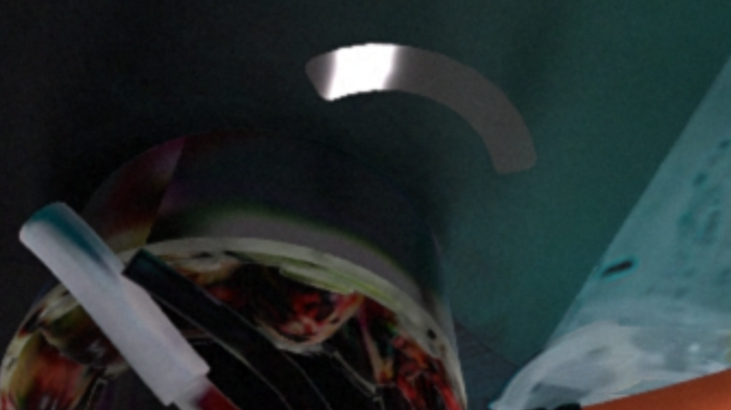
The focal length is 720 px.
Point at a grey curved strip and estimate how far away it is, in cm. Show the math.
Position in the image: (509, 140)
Endpoints: (328, 52), (531, 139)
Size in pixels = √((531 − 328)² + (139 − 52)²) = 221 px
True size ≈ 6.5 cm
Depth = focal length × true size / size in pixels = 720 × 6.5 / 221 = 21.2 cm
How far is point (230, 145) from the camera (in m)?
0.191
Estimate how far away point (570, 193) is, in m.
0.231
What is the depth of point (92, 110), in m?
0.204
